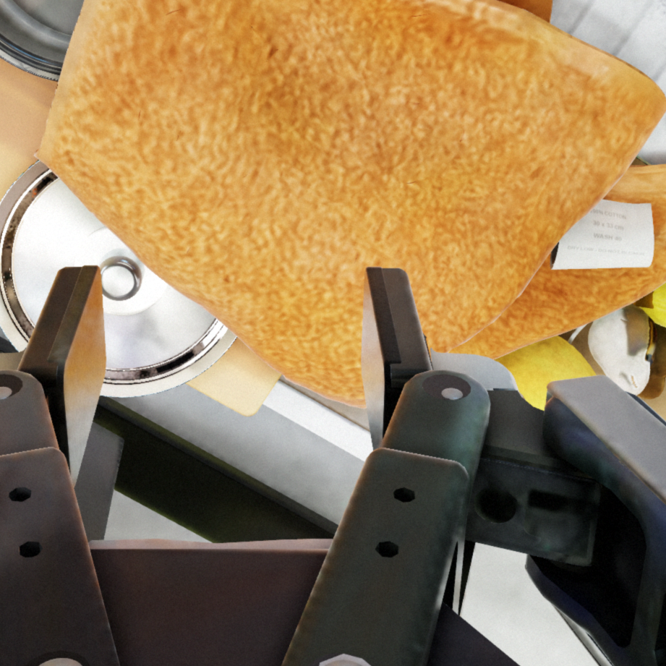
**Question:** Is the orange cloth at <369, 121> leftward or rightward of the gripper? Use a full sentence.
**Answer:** The lateral correction needed for the orange cloth at <369, 121> is to the right.

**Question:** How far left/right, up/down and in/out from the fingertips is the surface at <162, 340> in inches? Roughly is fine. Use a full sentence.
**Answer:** In gripper coordinates, the offset from the fingertips to the surface at <162, 340> is 1 in to the left, 4 in down and 7 in forward.

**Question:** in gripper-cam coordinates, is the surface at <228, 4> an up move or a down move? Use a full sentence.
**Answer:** For the jaws to point directly at the surface at <228, 4>, the camera frame direction is up.

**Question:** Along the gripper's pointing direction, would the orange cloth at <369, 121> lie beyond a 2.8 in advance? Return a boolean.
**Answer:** True

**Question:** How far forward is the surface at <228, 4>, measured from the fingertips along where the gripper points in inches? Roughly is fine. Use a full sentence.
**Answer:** The approach depth from the fingertips to the surface at <228, 4> is about 6 in.

